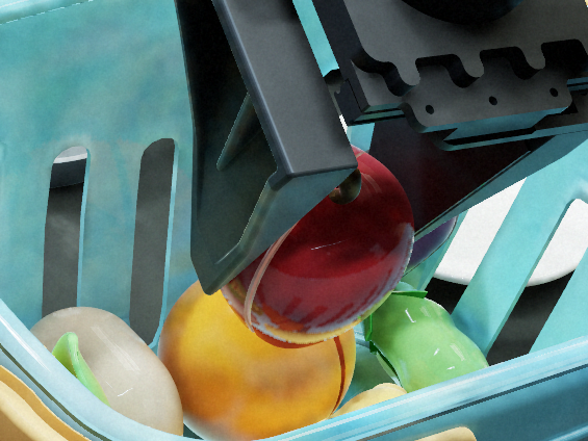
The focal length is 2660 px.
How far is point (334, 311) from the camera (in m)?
0.679
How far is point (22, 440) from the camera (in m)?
0.606
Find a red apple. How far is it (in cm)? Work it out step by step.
Position in the image: (303, 290)
Edges: (265, 341), (405, 192)
Span in pixels = sqrt((405 - 265)^2 + (341 - 192)^2) = 204 px
Physical span: about 5.4 cm
Depth = focal length * physical span / span in pixels = 2660 * 5.4 / 204 = 70.4 cm
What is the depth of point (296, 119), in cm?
62.1
